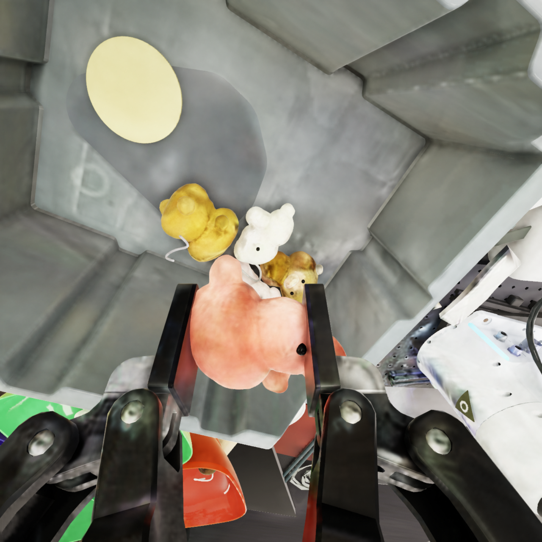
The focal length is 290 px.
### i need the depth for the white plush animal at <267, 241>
Approx. 0.263 meters.

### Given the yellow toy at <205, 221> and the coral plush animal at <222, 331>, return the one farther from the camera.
The yellow toy.

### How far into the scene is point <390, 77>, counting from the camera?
Approx. 0.194 meters.

